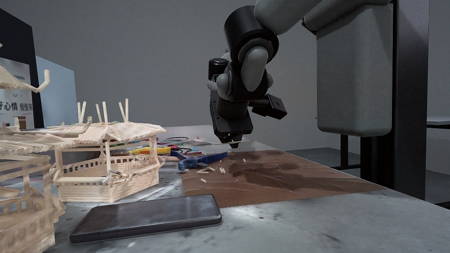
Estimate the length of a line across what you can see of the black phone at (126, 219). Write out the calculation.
Physical size ≈ 16.8 cm
Opposite edges: (75, 226), (218, 207)
Size in the image = sqrt((218 - 75)^2 + (226 - 207)^2) = 144 px
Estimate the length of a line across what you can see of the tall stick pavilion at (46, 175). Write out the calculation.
Physical size ≈ 12.1 cm
Opposite edges: (46, 130), (46, 249)
Size in the image = 249 - 130 = 119 px
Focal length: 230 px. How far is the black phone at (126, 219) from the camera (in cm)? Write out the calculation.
Depth = focal length * physical size / size in the image = 230 * 16.8 / 144 = 26.8 cm
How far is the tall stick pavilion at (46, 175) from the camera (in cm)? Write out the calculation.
Depth = focal length * physical size / size in the image = 230 * 12.1 / 119 = 23.4 cm
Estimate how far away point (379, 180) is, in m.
0.610
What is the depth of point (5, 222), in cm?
25.3
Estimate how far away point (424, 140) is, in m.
0.581
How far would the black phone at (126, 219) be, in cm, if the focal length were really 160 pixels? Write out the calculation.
Depth = focal length * physical size / size in the image = 160 * 16.8 / 144 = 18.7 cm
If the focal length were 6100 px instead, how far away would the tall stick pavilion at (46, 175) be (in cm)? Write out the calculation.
Depth = focal length * physical size / size in the image = 6100 * 12.1 / 119 = 620.3 cm
